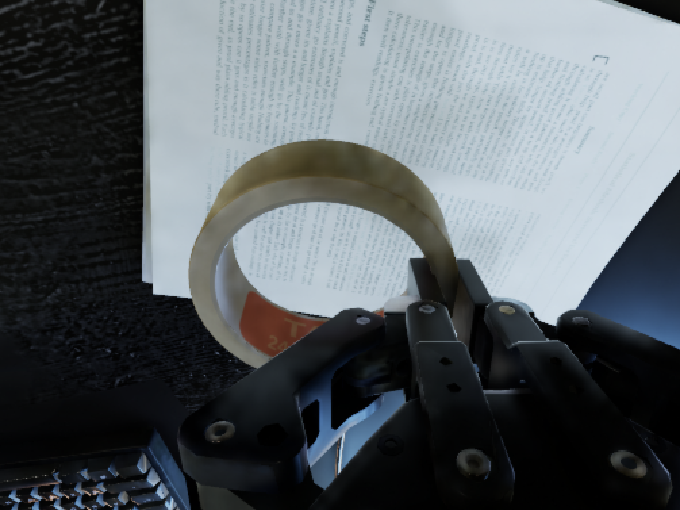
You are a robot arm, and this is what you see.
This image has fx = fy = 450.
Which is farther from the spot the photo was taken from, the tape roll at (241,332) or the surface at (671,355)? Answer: the tape roll at (241,332)
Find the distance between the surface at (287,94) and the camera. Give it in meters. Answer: 0.224 m
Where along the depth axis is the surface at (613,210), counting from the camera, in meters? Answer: 0.256 m
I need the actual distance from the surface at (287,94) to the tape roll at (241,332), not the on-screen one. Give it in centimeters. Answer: 11.9 cm
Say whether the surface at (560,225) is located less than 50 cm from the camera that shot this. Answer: yep
